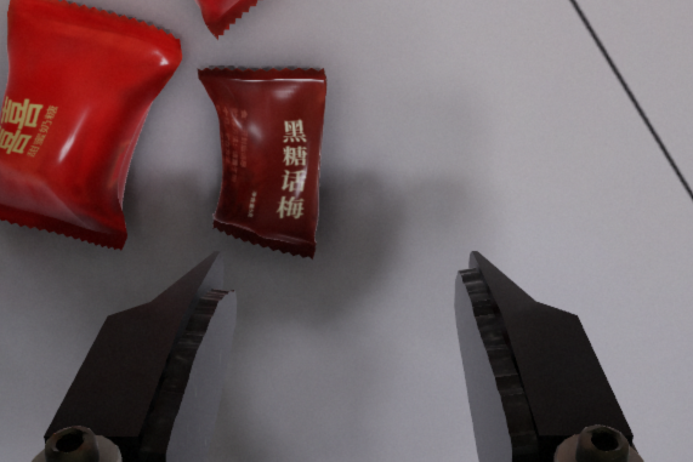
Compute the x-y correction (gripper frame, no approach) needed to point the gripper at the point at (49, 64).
left: 7.4 centimetres, then up: 2.3 centimetres
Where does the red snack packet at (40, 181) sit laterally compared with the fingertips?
left: 7.7 centimetres
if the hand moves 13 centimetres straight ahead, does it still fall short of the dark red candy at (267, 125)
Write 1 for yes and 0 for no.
0
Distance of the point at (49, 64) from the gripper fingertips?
9.8 centimetres
